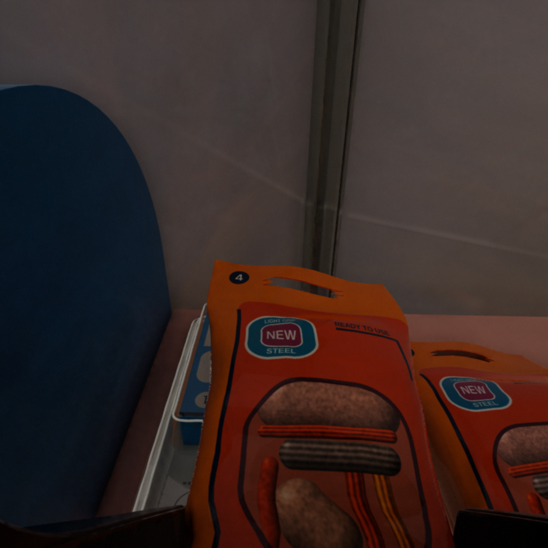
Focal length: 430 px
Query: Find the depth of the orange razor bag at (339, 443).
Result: Its depth is about 0.106 m.
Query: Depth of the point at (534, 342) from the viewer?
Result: Somewhere near 0.227 m.
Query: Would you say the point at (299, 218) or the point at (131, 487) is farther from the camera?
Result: The point at (299, 218), it's more distant.
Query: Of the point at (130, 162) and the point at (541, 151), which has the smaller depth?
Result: Pretty sure it's the point at (130, 162).
